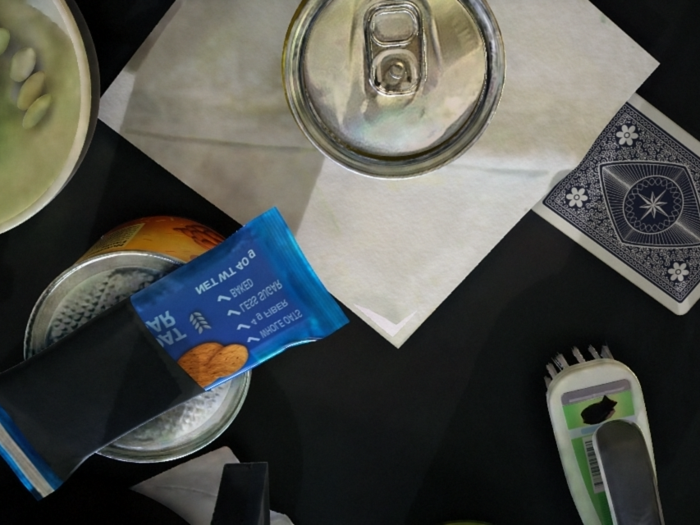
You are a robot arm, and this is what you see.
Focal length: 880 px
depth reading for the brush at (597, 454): 34.4cm
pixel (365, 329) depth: 39.1cm
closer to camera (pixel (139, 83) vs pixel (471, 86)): Pixel (471, 86)
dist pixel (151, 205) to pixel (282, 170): 6.0cm
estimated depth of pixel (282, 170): 36.5cm
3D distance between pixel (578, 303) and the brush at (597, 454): 7.3cm
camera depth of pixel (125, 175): 37.0cm
